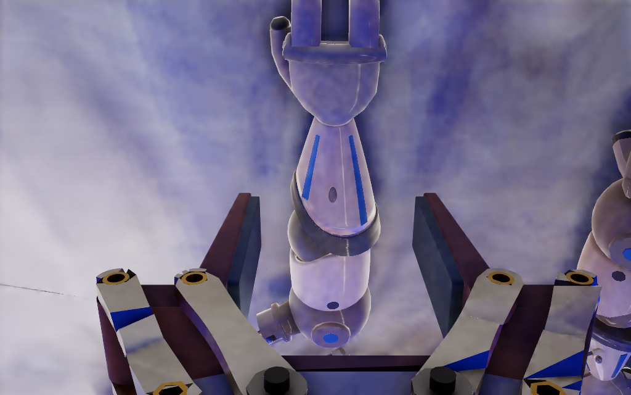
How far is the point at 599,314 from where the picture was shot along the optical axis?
23.9 cm

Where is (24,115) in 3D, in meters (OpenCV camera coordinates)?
(-0.102, -0.029, 0.207)

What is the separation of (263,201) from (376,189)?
0.045 meters

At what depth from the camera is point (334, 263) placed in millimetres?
215

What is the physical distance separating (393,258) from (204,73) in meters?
0.114

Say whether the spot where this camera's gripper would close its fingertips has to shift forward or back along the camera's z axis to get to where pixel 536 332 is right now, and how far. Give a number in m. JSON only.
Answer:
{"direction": "back", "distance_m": 0.072}

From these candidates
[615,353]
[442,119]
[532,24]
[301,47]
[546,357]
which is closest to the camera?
[546,357]

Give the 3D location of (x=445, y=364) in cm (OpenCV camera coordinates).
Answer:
(2.4, 3.1, 10.9)

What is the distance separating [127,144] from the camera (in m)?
0.217

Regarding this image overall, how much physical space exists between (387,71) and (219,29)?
0.057 m

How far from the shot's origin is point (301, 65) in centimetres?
17.1

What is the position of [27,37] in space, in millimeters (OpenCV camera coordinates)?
(-91, -51, 187)

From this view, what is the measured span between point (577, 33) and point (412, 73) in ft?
0.177

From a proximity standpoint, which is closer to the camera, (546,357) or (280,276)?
(546,357)

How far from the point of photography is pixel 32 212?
237mm

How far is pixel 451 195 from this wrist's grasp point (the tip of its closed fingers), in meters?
0.053

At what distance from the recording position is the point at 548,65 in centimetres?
19.9

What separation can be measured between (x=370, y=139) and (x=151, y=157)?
0.267 ft

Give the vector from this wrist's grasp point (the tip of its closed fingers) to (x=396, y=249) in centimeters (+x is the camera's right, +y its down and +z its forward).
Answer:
(2.7, 1.5, 4.2)

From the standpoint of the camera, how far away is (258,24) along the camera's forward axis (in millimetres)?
185

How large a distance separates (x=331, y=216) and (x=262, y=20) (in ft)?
0.220

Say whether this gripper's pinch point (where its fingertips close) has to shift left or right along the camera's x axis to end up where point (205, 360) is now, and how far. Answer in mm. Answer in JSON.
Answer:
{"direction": "left", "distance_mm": 34}

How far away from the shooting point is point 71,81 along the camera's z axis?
19.8 centimetres

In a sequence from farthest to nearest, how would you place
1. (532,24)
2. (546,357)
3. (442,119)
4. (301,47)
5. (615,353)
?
(615,353) > (442,119) > (532,24) > (301,47) > (546,357)

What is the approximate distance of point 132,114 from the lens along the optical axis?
208 mm

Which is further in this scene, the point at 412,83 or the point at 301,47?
the point at 412,83

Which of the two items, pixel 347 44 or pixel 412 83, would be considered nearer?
pixel 347 44
